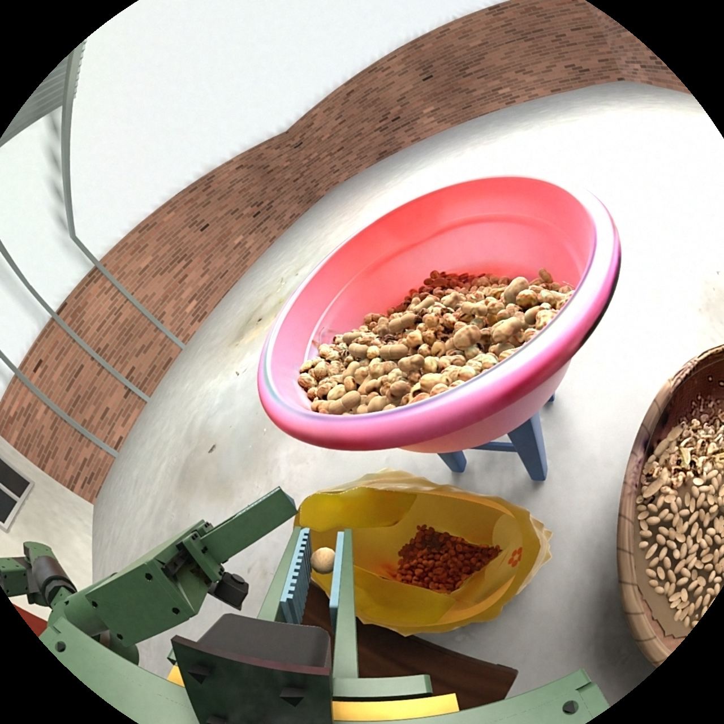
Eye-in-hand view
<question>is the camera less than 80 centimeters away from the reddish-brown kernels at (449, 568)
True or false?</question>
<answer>true</answer>
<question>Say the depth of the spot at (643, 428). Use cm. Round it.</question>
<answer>28</answer>
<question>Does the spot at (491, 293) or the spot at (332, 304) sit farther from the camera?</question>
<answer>spot at (332, 304)</answer>
